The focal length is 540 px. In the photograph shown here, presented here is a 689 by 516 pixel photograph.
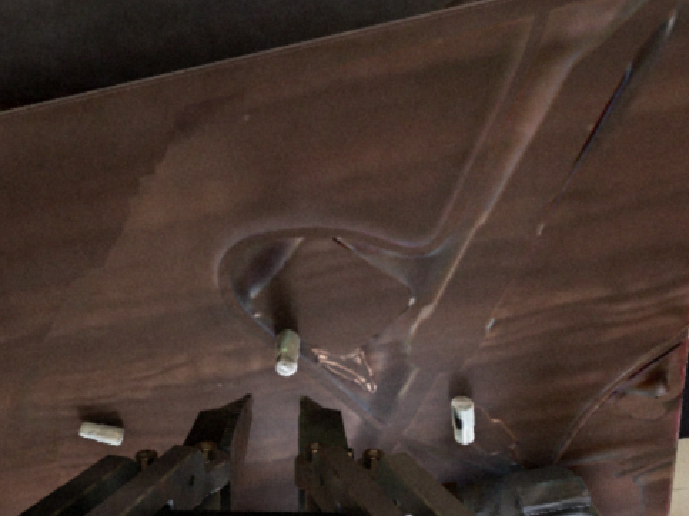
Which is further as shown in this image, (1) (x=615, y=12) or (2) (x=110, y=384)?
(2) (x=110, y=384)

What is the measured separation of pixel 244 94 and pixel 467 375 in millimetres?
159

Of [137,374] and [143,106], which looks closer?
[143,106]

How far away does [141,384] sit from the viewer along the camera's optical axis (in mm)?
248

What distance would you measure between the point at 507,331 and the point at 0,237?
219 mm

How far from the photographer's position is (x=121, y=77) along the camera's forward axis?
0.39 m

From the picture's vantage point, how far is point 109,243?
21.7 cm

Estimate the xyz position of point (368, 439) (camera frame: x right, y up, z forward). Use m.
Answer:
(0.012, -0.090, 0.270)

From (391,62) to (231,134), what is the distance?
64 mm

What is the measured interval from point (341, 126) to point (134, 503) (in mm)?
150

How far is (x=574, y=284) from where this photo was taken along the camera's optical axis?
240 mm

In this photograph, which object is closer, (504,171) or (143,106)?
(143,106)

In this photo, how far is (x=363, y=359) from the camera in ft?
0.82

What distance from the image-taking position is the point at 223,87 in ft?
0.64

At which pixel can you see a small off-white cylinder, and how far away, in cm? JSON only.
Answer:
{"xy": [290, 351], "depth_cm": 22.6}

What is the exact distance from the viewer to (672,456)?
0.29 metres

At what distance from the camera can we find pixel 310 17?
0.38 metres

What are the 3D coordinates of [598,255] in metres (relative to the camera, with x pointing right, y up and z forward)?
(0.105, 0.001, 0.235)
